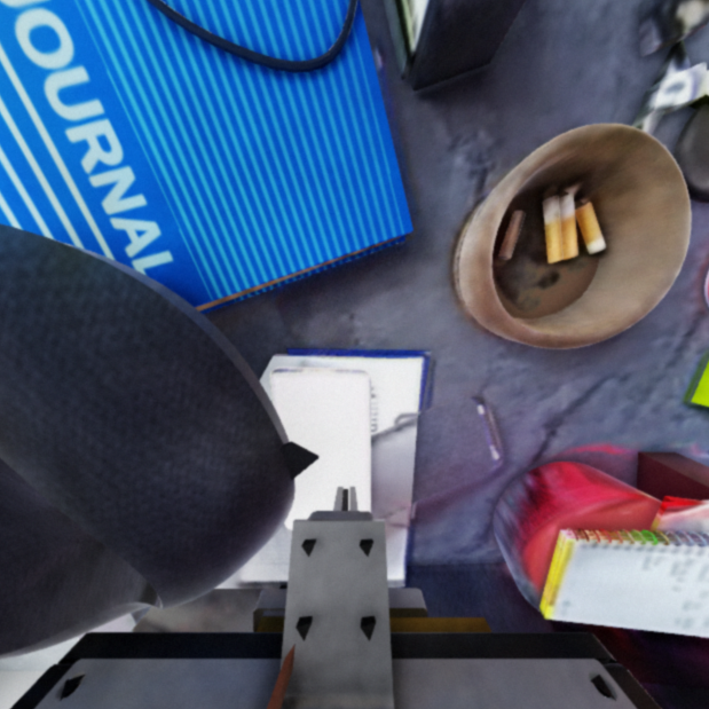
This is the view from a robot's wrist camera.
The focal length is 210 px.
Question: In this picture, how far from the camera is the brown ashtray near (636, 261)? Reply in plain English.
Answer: Maybe 133 mm.

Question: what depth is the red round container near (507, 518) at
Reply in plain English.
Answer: It's 185 mm away.

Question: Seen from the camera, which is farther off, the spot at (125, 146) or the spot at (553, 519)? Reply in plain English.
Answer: The spot at (553, 519).

